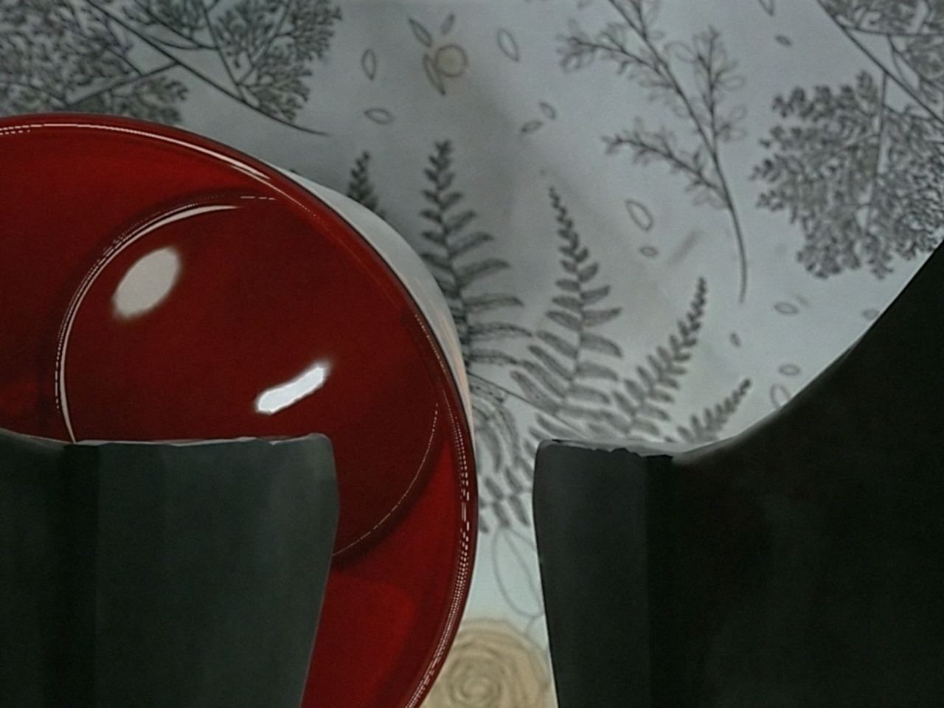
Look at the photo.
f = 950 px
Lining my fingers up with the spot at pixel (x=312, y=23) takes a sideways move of 3.3cm to the left.
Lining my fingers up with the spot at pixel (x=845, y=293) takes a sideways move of 9.8cm to the right.
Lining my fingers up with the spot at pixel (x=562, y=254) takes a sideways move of 2.7cm to the right.
